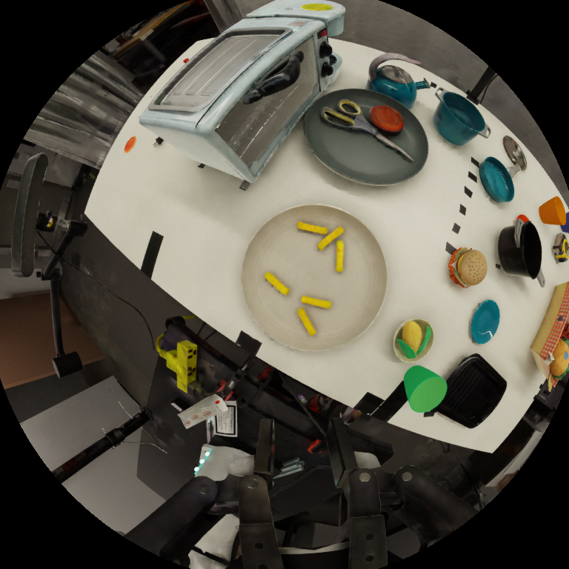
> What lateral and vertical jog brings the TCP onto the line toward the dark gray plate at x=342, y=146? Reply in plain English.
About 10.4 cm right and 31.3 cm up.
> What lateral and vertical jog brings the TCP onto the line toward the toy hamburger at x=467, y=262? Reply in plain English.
About 30.5 cm right and 9.6 cm up.
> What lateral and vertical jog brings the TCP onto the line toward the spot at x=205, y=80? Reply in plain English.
About 12.5 cm left and 36.5 cm up.
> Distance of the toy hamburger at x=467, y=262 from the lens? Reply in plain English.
25.4 cm, roughly.
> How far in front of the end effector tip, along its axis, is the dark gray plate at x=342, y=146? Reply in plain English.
Around 28.3 cm to go.
